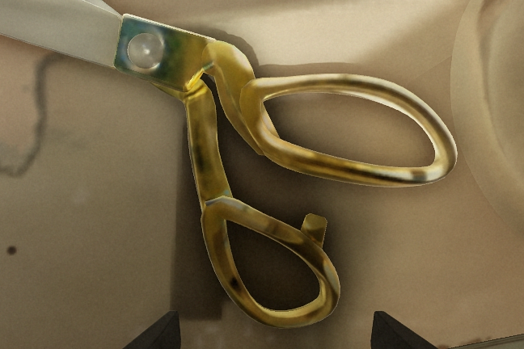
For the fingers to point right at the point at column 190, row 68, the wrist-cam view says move up.
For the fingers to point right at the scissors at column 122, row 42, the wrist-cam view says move up.
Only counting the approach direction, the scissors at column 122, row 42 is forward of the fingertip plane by 5.1cm.
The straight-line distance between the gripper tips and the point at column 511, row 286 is 10.0cm.
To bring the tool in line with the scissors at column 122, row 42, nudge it left.
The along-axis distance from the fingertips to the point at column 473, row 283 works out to 2.8cm.
